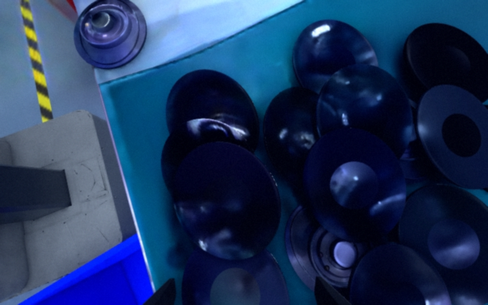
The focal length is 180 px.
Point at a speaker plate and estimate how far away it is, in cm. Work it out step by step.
Pixel: (454, 117)
Opposite edges: (451, 85), (451, 182)
Size in the image = 182 - 85 = 97 px
True size ≈ 7.5 cm
Depth = focal length × true size / size in the image = 180 × 7.5 / 97 = 13.9 cm
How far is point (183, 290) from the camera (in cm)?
12.0
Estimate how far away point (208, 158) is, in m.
0.12
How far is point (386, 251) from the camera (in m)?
0.12
